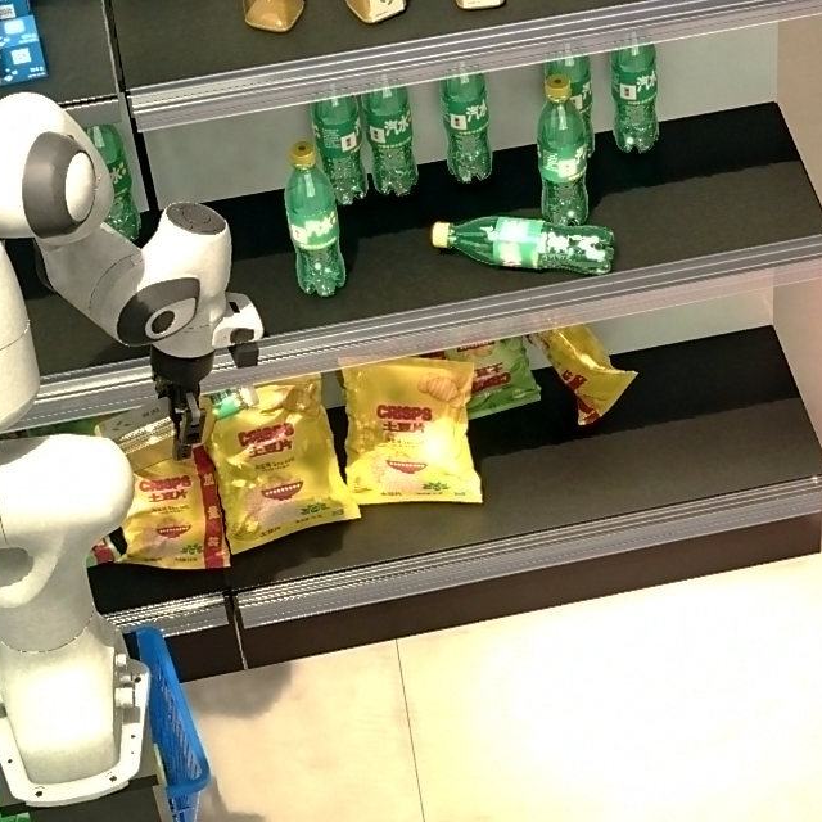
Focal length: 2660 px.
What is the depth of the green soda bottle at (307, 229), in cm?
331.1
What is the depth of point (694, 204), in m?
3.503
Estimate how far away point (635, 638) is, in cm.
381.8
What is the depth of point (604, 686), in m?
3.761
